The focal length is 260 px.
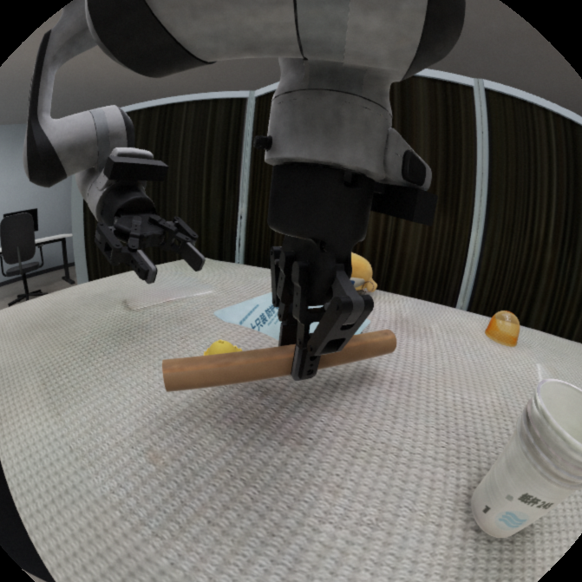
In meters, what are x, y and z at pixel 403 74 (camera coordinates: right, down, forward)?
(0.059, -0.115, 0.093)

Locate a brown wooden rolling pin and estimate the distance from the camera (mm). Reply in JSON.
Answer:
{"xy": [190, 374], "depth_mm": 185}

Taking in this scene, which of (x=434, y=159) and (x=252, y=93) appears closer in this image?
(x=434, y=159)

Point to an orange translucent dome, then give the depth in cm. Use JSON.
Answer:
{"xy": [507, 321], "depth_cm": 37.1}

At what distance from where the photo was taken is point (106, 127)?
0.808 ft

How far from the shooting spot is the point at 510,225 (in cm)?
53.5

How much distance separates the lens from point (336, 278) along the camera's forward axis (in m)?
0.162

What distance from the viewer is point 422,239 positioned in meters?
0.667

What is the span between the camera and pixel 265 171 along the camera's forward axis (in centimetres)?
88.6

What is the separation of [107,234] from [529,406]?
0.405 metres

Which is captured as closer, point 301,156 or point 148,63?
point 148,63

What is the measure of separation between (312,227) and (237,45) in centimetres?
11.2

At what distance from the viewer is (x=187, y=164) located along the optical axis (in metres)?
0.912

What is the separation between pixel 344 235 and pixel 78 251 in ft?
4.395

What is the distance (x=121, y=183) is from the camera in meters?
0.290

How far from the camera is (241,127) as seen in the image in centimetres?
88.3

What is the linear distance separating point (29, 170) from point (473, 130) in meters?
0.986

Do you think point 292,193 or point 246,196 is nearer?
point 292,193

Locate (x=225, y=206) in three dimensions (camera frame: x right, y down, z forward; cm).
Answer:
(-26.3, -34.1, 97.7)
